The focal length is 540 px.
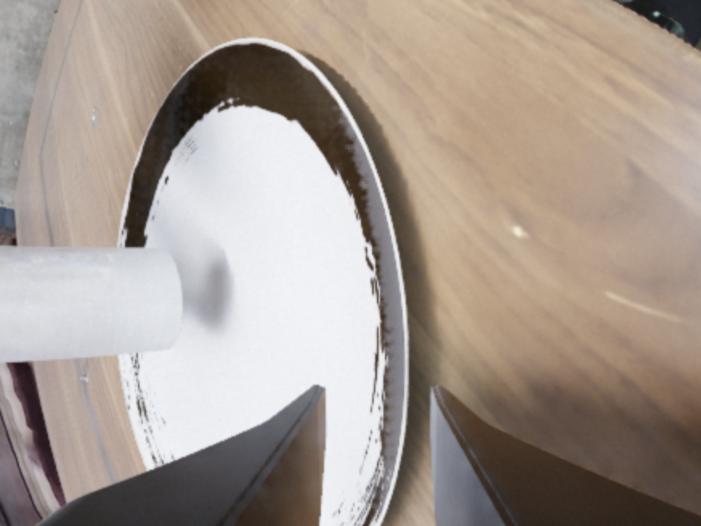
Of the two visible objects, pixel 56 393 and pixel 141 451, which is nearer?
pixel 141 451

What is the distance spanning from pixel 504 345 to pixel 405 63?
96 millimetres

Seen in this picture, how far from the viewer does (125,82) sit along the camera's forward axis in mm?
398

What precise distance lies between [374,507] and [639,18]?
16.1 centimetres

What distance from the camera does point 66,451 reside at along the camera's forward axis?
1.887 ft

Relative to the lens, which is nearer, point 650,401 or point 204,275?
point 650,401

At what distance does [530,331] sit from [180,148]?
0.224 m

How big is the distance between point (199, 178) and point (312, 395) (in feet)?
0.648

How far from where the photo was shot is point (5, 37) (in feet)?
2.474

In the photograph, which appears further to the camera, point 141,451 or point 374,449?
point 141,451

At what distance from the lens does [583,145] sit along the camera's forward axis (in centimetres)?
12.5

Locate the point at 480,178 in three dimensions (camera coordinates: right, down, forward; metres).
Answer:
(0.037, -0.024, 0.149)

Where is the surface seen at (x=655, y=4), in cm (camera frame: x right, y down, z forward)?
(47.9, -39.9, 68.5)

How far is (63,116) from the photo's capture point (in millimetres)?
597

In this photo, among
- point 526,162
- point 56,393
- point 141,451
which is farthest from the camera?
point 56,393

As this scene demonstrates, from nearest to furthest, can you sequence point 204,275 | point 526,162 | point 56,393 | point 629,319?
1. point 629,319
2. point 526,162
3. point 204,275
4. point 56,393

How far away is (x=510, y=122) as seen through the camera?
0.141m

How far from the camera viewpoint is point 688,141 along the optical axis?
0.342ft

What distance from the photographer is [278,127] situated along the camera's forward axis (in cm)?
21.8

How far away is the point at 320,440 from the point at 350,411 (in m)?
0.083

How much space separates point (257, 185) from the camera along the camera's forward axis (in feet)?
0.761

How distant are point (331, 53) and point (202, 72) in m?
0.089

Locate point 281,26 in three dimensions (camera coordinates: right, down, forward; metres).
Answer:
(-0.032, -0.106, 0.227)
